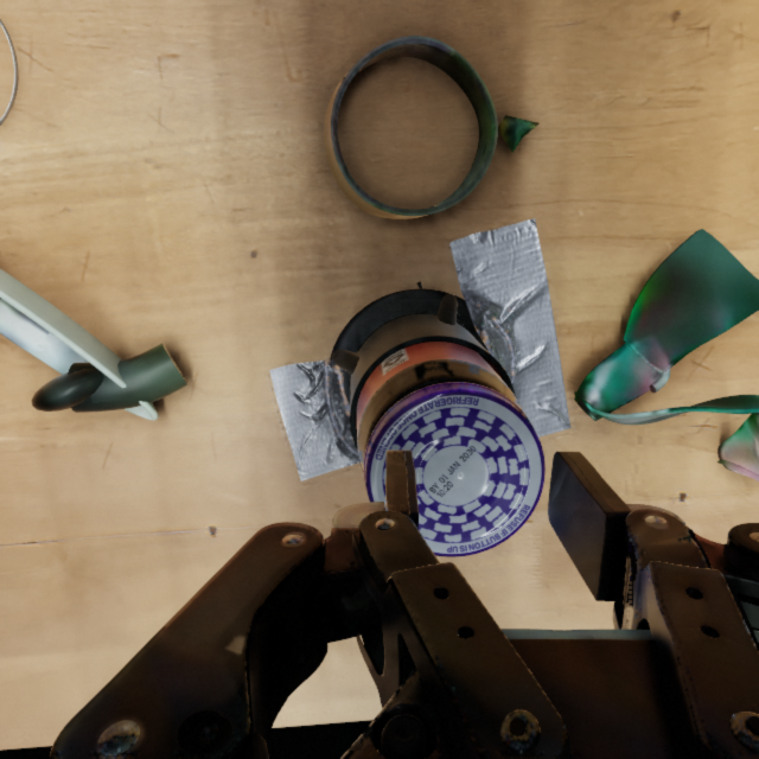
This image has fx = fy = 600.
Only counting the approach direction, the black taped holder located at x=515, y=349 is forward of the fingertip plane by 18 centimetres.
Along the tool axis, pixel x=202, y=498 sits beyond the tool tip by 17 centimetres.
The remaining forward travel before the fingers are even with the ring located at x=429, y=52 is 17 centimetres.
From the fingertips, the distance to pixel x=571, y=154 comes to 23 centimetres.
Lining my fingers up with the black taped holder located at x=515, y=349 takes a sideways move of 5 centimetres right.
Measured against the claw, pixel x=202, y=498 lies left.
